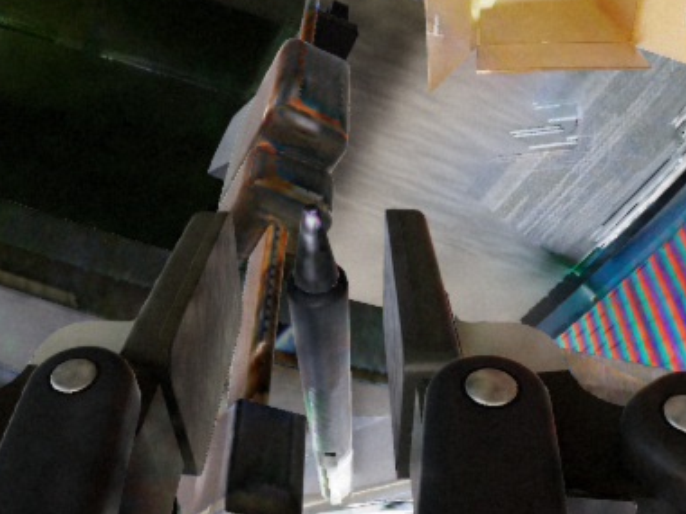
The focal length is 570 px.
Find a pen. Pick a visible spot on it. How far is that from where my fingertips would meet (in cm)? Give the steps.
Where the fingertips would meet: pixel (309, 263), depth ≈ 9.5 cm
Pen: pixel (311, 282), depth ≈ 9.1 cm
Ahead = object depth - fingertip depth = 9.1 - 9.5 = -0.4 cm
Right of the fingertips ≈ 0.1 cm
Down from the fingertips ≈ 0.3 cm
Straight-line distance = sqrt(ahead^2 + right^2 + down^2) = sqrt((-0.4)^2 + 0.1^2 + 0.3^2) = 0.5 cm
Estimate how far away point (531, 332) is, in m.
0.064
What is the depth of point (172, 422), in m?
0.061
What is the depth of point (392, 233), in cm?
8.1
